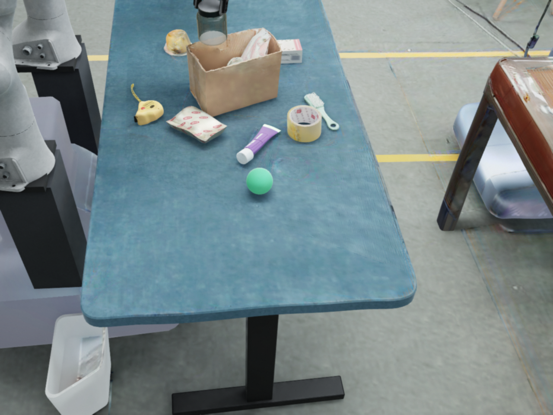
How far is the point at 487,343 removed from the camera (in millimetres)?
2129

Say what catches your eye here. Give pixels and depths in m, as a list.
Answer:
- red patterned snack bag (190,120): 1.648 m
- jar (206,35): 1.609 m
- bin (88,368): 1.856 m
- jelly cup (179,47): 1.893 m
- yellow tape measure (144,116): 1.657 m

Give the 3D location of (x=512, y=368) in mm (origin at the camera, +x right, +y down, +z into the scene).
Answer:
(792, 538, 2067)

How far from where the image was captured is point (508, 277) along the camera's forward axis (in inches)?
91.58

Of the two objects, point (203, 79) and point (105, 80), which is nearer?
point (203, 79)

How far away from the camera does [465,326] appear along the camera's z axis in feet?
7.125

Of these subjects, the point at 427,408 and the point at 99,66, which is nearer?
the point at 427,408

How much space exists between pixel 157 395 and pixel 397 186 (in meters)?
1.317

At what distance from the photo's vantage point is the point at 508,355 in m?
2.100

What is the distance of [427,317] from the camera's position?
2190mm

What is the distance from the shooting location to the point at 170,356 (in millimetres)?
2046

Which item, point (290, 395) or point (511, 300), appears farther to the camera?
point (511, 300)

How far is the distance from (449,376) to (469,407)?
0.113m

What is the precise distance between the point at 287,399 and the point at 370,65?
76.24 inches

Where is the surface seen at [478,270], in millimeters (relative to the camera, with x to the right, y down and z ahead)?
(766, 239, 2343)

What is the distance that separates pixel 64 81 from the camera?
1.875m

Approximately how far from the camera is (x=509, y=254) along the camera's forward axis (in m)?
2.402

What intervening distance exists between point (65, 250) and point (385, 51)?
2237 mm
